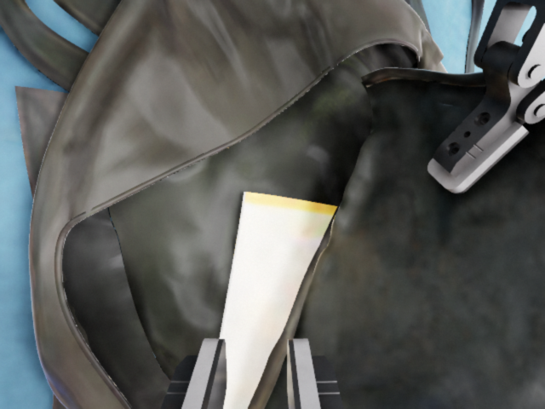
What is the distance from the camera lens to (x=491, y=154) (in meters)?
0.143

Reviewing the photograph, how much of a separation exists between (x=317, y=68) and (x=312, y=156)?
0.061 metres

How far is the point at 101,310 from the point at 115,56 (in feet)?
0.440

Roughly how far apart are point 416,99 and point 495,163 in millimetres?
78

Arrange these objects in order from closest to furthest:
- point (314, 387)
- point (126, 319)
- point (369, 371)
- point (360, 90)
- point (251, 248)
point (314, 387) < point (369, 371) < point (126, 319) < point (251, 248) < point (360, 90)

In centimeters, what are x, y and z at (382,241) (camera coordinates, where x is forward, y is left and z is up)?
(18.1, -5.9, -2.0)

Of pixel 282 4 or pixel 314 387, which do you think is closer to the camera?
pixel 314 387

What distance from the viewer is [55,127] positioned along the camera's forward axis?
163 millimetres

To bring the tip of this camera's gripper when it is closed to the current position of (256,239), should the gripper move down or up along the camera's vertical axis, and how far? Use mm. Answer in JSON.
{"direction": "up", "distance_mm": 34}

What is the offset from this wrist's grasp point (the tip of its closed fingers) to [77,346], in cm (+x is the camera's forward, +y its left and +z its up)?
(5.4, 9.0, -1.3)

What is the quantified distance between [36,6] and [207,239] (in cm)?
14.4

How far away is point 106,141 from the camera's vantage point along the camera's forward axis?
0.547 feet

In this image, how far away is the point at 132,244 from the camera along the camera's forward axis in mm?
188

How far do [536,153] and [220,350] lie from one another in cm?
15.2

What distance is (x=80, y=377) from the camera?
0.167 meters

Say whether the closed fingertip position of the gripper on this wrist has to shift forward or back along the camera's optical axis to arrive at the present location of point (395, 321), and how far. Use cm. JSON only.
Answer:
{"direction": "forward", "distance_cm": 4.8}

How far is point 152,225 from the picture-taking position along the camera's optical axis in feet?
0.621

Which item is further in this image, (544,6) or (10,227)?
(10,227)

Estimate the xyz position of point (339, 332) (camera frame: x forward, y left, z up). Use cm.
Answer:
(18.1, -3.6, -6.8)

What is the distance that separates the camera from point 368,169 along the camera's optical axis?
0.686 ft

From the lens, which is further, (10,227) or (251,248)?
(251,248)

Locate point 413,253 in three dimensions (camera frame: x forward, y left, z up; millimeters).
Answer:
(167, -69, -24)

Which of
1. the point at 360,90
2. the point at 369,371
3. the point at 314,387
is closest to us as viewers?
the point at 314,387

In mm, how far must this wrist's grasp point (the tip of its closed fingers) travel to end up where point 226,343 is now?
112

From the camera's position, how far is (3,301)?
16.7 centimetres

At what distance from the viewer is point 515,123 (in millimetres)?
139

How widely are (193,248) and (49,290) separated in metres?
0.074
